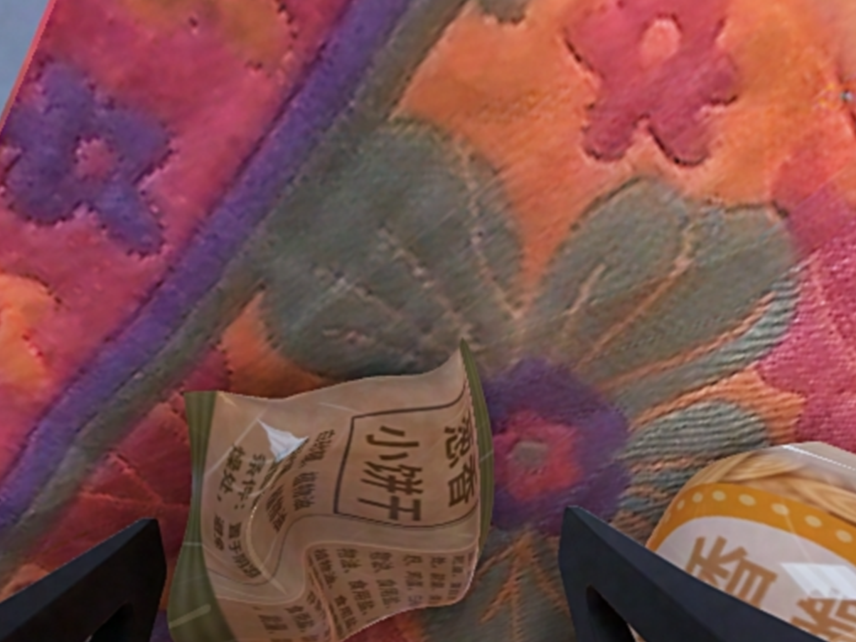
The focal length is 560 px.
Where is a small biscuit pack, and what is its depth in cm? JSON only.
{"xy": [358, 476], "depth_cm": 9.8}
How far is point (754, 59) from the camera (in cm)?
9.5
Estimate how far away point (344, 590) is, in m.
0.108
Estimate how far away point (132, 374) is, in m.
0.111
